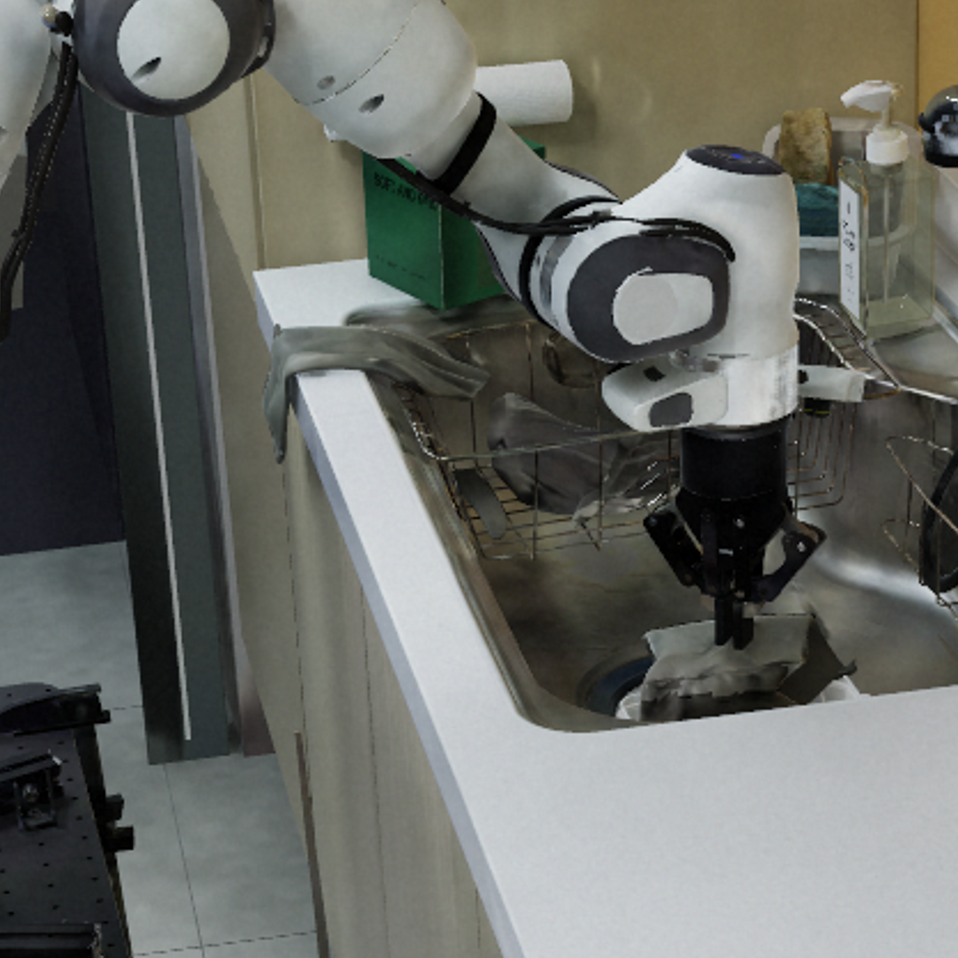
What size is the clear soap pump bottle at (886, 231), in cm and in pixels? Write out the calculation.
Physical size ≈ 14.6 cm
Opposite edges: (886, 165), (886, 337)
Size in the image = 337 − 165 = 172 px
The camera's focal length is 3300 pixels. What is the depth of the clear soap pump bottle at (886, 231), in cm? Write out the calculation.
Distance = focal length × physical size ÷ size in the image = 3300 × 14.6 ÷ 172 = 280.1 cm
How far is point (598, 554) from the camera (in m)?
2.85
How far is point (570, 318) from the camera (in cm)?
217.7
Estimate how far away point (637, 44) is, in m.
2.95
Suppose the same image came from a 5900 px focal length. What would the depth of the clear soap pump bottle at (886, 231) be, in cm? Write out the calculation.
Distance = focal length × physical size ÷ size in the image = 5900 × 14.6 ÷ 172 = 500.8 cm
